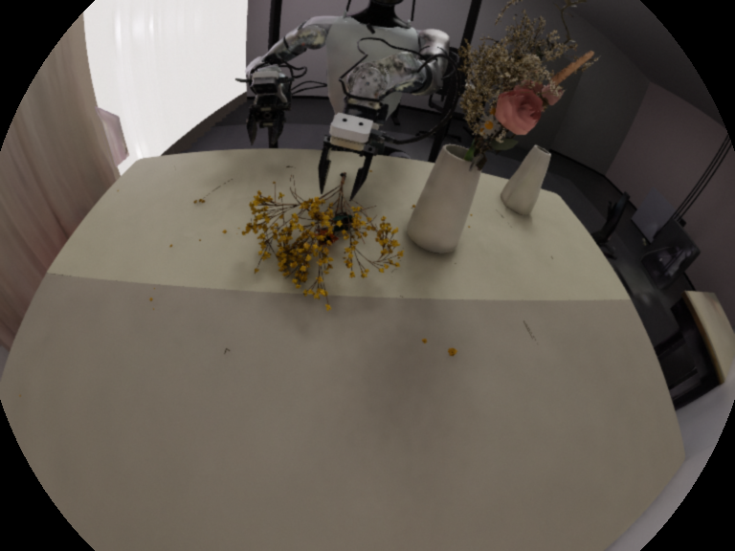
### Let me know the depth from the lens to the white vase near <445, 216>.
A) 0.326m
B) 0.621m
A

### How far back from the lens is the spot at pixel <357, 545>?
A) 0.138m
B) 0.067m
A

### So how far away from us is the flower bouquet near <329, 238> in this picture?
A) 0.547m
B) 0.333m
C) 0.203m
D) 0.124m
B

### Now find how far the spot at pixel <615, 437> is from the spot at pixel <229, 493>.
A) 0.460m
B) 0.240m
A

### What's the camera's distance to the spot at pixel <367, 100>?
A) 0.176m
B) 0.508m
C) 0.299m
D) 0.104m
C

